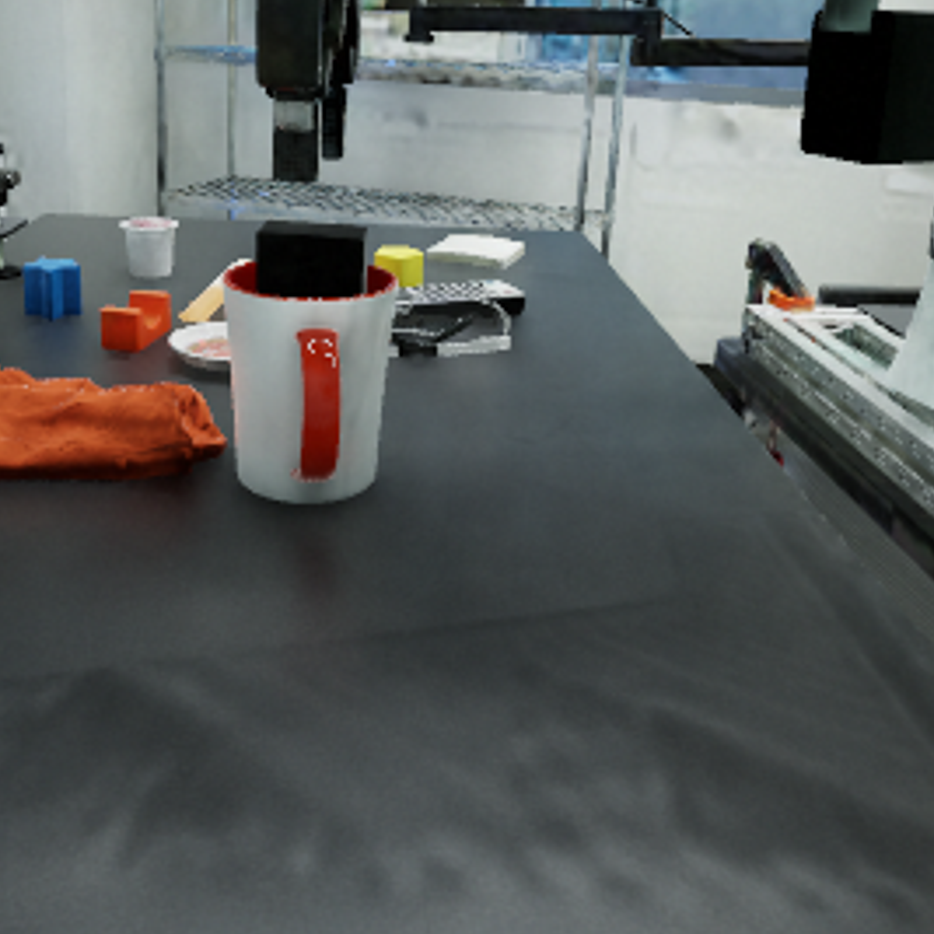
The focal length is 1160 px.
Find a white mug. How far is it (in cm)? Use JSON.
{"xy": [327, 383], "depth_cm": 52.8}
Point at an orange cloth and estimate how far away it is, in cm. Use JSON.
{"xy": [75, 435], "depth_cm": 61.5}
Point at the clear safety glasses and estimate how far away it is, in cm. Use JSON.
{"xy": [435, 309], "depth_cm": 87.6}
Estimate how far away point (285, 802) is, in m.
0.374
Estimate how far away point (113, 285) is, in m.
0.997
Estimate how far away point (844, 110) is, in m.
0.205
